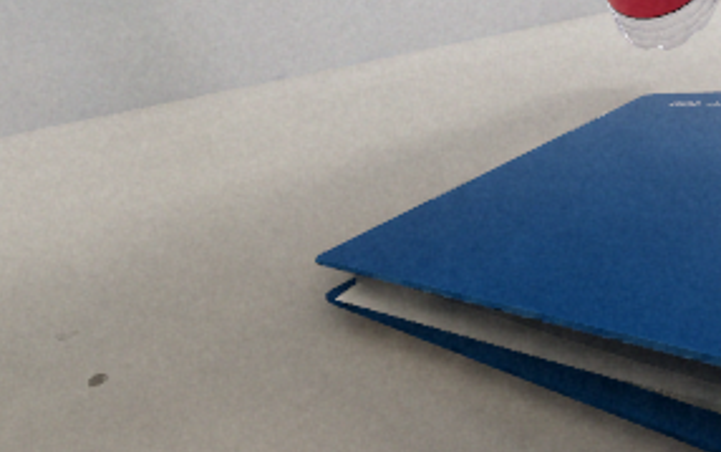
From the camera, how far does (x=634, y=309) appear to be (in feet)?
0.279

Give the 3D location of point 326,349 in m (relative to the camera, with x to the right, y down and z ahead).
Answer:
(-0.006, 0.028, 0.126)

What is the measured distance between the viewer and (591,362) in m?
0.089

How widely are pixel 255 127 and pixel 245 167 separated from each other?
0.312ft

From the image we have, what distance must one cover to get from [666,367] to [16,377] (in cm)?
13.9

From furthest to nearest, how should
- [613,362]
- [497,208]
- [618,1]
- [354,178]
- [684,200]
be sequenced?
[618,1] > [354,178] > [497,208] > [684,200] > [613,362]

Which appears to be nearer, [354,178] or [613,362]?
[613,362]

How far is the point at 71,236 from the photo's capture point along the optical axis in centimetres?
23.4

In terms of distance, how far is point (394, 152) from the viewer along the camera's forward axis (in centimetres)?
27.1

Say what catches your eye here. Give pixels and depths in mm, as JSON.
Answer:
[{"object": "blue binder", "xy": [651, 271], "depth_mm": 95}]

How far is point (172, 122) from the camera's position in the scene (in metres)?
0.438

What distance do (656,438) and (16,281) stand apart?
193mm

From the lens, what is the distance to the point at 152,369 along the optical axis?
0.436 feet

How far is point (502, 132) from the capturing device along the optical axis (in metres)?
0.275

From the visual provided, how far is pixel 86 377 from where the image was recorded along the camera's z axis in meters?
0.136

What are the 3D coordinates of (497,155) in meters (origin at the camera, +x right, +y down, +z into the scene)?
(0.061, -0.029, 0.241)

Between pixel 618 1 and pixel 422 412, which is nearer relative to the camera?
pixel 422 412

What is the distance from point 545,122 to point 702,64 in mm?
165
